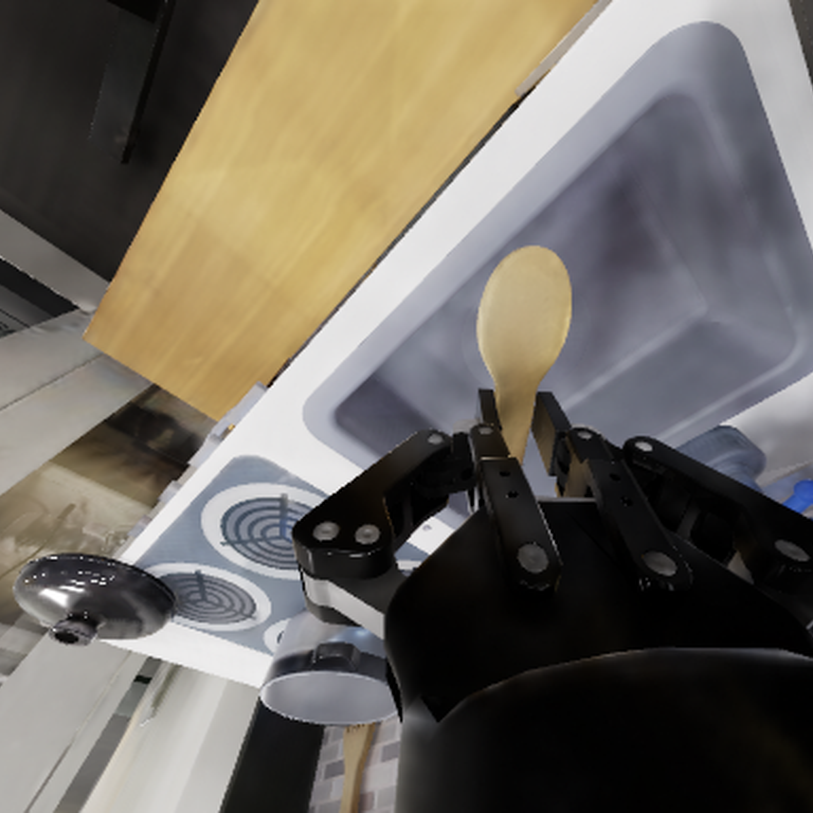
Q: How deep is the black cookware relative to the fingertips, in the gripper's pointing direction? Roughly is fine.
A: 1 in
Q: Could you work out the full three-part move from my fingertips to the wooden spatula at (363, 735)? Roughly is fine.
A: left by 4 in, down by 15 in and forward by 1 in
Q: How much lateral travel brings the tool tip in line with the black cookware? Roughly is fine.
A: left by 12 in
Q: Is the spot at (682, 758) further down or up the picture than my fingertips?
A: down
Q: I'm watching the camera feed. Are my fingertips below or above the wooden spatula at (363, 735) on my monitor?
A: above
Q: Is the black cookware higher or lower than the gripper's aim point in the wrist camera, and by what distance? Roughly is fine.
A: down by 8 in
